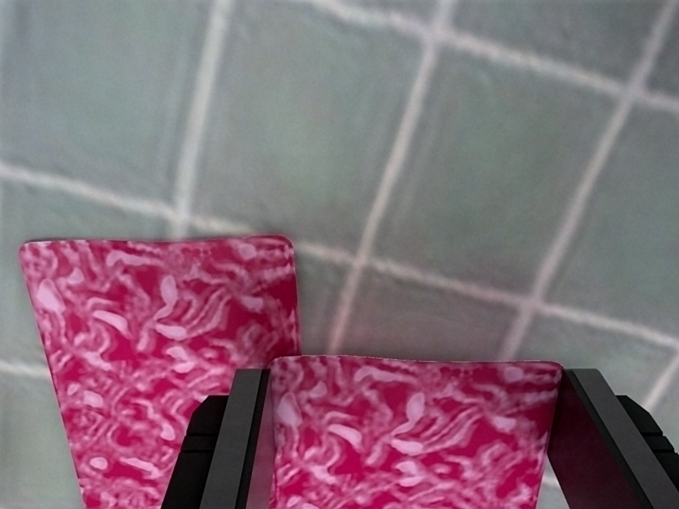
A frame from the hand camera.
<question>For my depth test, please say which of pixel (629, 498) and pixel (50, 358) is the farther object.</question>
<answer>pixel (50, 358)</answer>
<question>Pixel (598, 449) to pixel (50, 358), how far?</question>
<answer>5 in</answer>
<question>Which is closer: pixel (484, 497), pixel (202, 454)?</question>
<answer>pixel (202, 454)</answer>
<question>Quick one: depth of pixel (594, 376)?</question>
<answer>5 in</answer>
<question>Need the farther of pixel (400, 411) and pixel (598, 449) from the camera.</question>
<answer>pixel (400, 411)</answer>
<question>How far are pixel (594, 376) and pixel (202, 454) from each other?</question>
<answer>3 in</answer>
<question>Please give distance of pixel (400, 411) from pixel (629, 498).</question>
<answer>2 in</answer>
